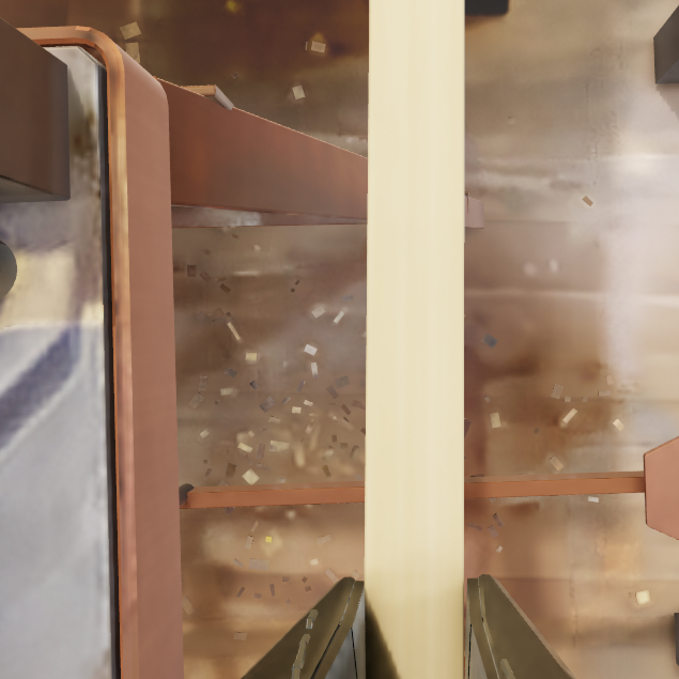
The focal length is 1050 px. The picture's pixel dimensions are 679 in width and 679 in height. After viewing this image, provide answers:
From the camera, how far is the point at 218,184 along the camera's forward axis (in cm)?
27.7

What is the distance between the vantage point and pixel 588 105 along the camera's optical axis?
1.123m

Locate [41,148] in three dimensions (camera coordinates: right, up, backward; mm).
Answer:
(-52, 34, -190)

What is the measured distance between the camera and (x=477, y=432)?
3.740 feet

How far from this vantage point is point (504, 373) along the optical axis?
1136mm

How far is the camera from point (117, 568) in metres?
0.210

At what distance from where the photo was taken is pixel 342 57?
114.7cm

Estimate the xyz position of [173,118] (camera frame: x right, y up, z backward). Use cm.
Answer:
(-3.9, 5.2, -24.8)

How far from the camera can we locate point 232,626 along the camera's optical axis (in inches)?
45.92

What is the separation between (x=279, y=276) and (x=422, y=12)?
1.047m

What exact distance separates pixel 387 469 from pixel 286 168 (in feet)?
0.791

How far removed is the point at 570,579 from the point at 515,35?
59.6 centimetres

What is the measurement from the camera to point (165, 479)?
22.9 cm

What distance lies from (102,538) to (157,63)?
1031mm

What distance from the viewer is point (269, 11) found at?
1.153 metres

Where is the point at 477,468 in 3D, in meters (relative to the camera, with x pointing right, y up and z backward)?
(0.150, -0.139, -1.140)

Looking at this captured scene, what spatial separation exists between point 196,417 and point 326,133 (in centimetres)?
34.0
